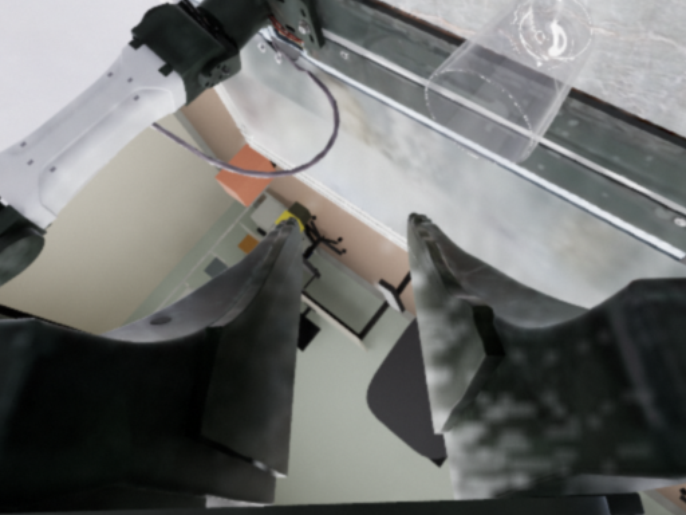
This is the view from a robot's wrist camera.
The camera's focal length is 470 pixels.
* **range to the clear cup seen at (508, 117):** 346 millimetres
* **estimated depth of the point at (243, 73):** 786 millimetres
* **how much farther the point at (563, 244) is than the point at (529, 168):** 76 millimetres
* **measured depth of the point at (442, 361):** 98 millimetres
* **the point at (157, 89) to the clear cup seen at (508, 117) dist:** 333 millimetres
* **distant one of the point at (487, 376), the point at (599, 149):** the point at (599, 149)
